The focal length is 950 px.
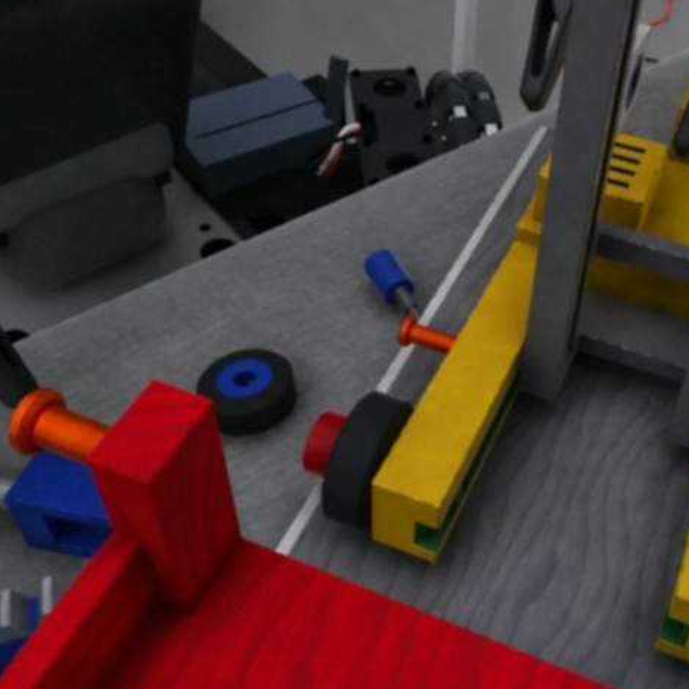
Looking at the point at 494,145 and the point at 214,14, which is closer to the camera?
the point at 494,145

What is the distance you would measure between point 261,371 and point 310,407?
17 mm

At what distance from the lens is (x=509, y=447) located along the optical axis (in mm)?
234

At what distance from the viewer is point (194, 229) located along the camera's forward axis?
667 mm

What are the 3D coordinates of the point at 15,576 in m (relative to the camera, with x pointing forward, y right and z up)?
(0.239, -0.075, -0.053)

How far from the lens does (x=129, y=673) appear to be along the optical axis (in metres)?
0.118

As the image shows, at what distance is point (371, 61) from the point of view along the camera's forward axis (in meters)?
1.070

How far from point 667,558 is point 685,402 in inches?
1.39

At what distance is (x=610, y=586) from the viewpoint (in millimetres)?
208

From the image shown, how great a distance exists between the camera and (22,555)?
0.243 metres

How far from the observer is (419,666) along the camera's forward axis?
116mm

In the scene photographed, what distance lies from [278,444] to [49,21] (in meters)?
0.282

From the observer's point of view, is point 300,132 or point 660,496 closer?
point 660,496

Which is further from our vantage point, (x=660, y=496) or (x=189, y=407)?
(x=660, y=496)

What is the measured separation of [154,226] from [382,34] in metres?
0.583

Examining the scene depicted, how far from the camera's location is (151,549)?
11.3 centimetres

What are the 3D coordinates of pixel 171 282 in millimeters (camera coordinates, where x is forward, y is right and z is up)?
(340, -59, 22)
